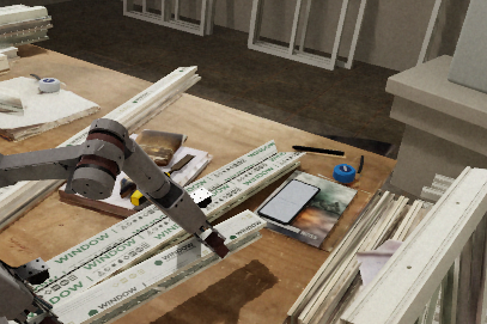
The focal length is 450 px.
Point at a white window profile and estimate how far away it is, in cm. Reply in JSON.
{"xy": [80, 306], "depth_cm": 67.5}
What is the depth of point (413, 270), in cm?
61.1
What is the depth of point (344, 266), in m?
0.940
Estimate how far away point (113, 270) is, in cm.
80.9
